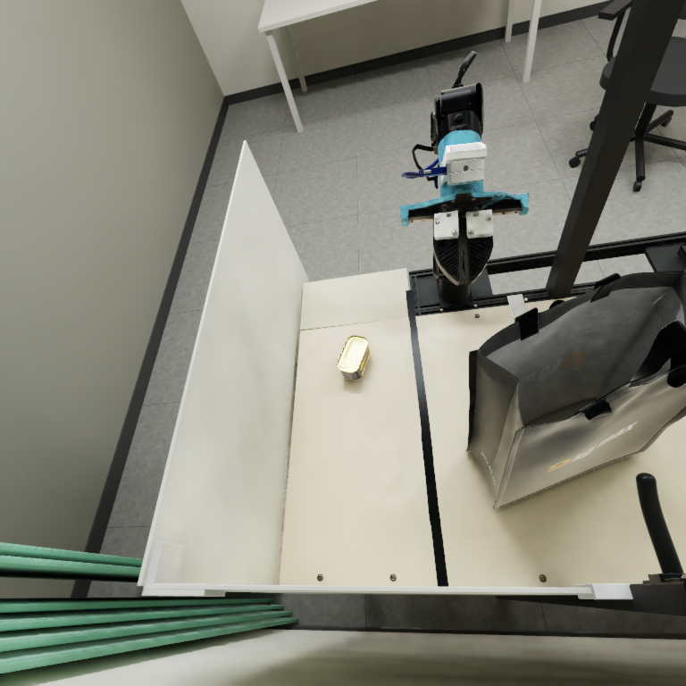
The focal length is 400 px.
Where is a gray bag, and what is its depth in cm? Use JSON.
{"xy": [565, 360], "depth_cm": 67.8}
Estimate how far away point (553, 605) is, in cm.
134.7
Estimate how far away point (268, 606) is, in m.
1.387
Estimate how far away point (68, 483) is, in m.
1.687
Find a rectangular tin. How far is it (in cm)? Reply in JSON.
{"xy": [355, 361], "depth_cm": 94.9}
